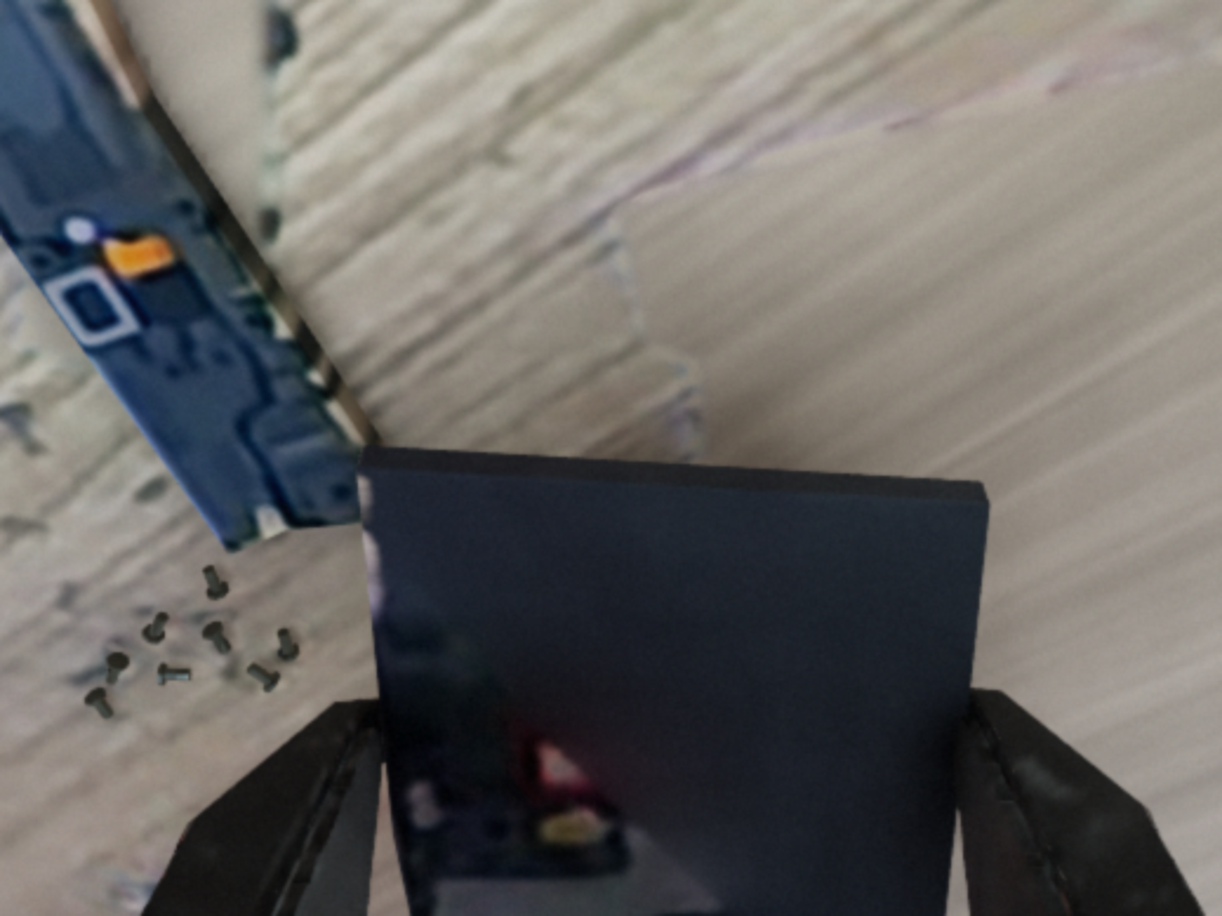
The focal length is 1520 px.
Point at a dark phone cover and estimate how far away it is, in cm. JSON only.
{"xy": [804, 627], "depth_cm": 10.9}
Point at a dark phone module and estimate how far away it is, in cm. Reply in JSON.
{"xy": [276, 417], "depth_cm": 15.2}
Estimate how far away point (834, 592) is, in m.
0.107
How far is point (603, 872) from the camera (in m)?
0.122
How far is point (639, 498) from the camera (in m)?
0.102
